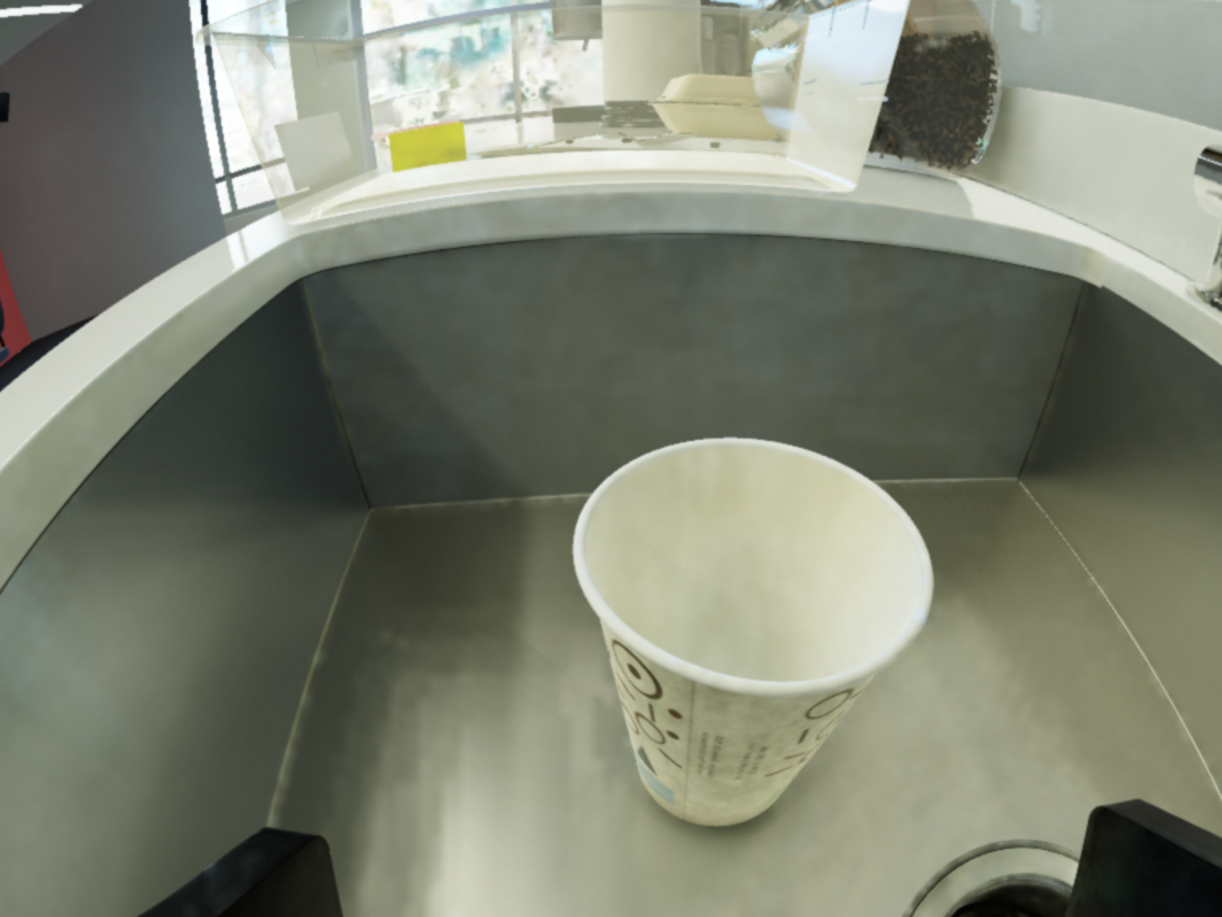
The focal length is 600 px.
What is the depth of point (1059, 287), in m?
0.26
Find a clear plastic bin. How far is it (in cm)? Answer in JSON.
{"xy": [465, 113], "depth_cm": 20.6}
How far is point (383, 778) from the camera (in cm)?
20.9
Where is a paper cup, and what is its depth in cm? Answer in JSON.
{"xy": [797, 566], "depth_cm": 19.1}
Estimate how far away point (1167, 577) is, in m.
0.22
